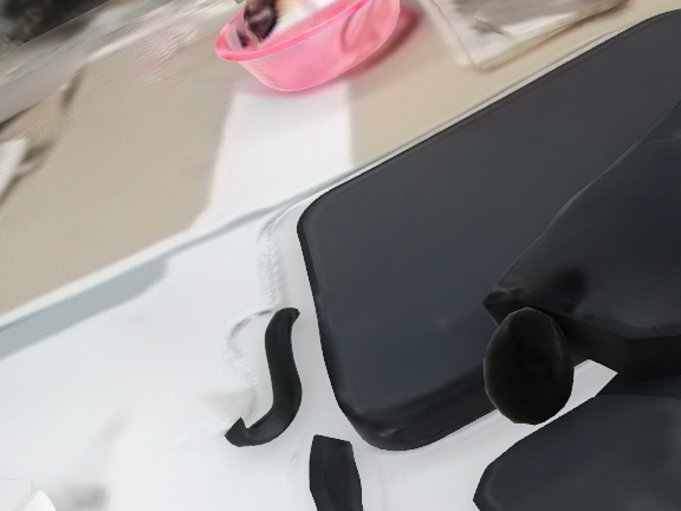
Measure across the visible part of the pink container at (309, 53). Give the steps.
True size ~ 21.5 cm
Edge pixels: (216, 52), (384, 42)
Apparent size = sqrt((384 - 216)**2 + (52 - 42)**2) = 168 px
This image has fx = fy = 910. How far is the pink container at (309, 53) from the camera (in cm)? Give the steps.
Depth = focal length * true size / apparent size = 910 * 21.5 / 168 = 116.5 cm
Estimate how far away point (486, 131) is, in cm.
84.7
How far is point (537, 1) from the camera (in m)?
1.046
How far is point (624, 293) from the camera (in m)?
0.554
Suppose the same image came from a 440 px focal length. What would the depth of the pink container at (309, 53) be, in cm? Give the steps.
Depth = focal length * true size / apparent size = 440 * 21.5 / 168 = 56.3 cm
